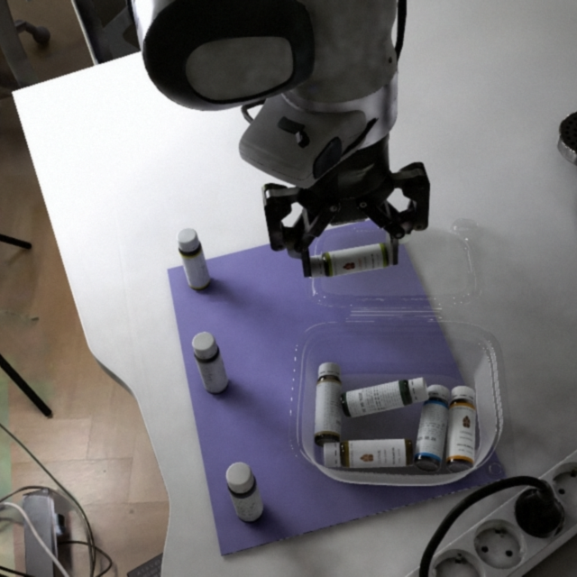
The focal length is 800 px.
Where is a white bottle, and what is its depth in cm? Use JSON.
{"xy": [398, 457], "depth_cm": 69.3}
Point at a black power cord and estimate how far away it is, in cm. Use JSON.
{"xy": [526, 479], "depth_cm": 58.4}
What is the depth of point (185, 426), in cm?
75.9
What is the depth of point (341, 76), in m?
0.55
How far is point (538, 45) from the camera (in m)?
1.06
